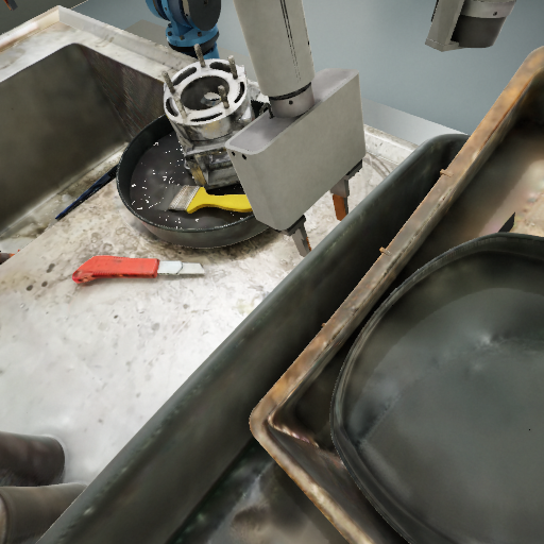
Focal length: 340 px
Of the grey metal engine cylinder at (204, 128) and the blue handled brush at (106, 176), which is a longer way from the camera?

the blue handled brush

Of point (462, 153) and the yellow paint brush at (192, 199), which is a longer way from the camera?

the yellow paint brush at (192, 199)

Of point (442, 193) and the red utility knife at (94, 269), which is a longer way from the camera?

the red utility knife at (94, 269)

